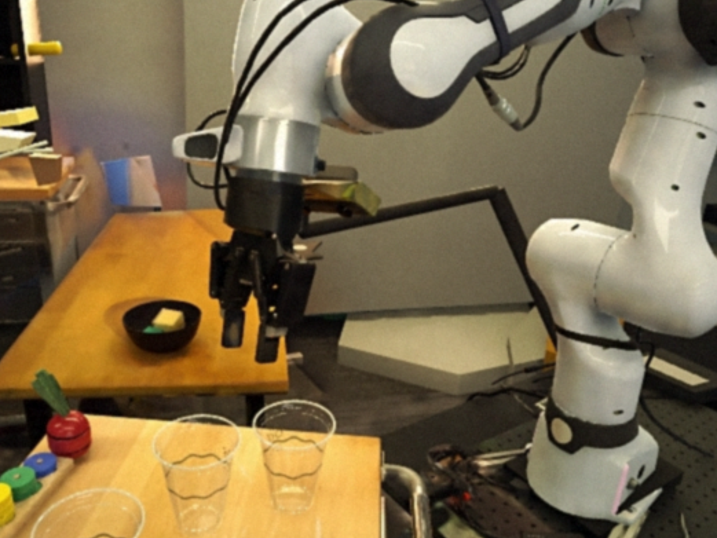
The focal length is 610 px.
Give the depth of the red toy radish seen at [46, 390] relative to the camera. Give it in millimeters. Digits only.
747
Tell which is farther away: the black bowl seen at [176, 339] or the clear plastic cup seen at [286, 434].
black bowl
From the camera's viewpoint, is point [441, 80] closer in than point [613, 480]?
yes
How far away from the viewer does point [548, 233] sit? Give it in millimeters. Digits only.
830
For point [425, 204] and point [705, 114], whose distance to the camera is larger?
point [425, 204]
Which is farther out, point [692, 388] or point [677, 6]?
point [692, 388]
